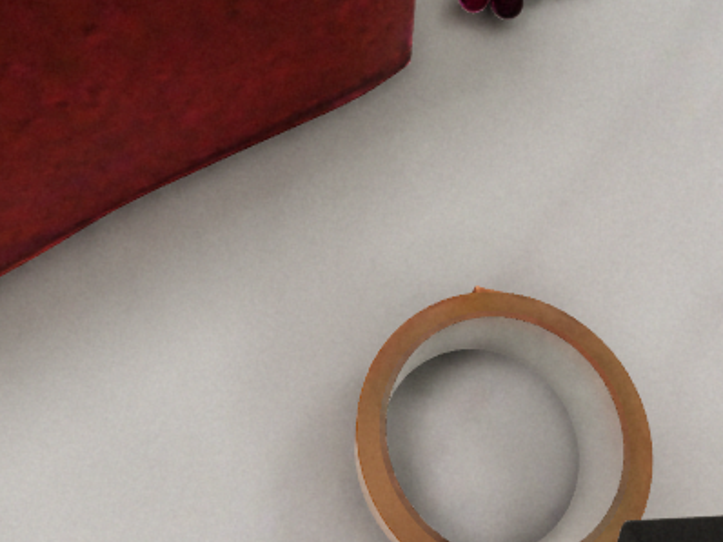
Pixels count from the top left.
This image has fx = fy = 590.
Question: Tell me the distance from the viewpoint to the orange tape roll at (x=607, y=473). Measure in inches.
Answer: around 7.6 inches

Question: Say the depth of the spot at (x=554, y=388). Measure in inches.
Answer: around 9.1 inches

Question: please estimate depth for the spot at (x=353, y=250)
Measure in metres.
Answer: around 0.256 metres

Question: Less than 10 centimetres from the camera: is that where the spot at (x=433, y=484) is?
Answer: no

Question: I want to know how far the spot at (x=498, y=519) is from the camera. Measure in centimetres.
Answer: around 21.4 centimetres

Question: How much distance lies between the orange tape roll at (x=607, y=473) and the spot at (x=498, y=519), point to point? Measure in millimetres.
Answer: around 44 millimetres

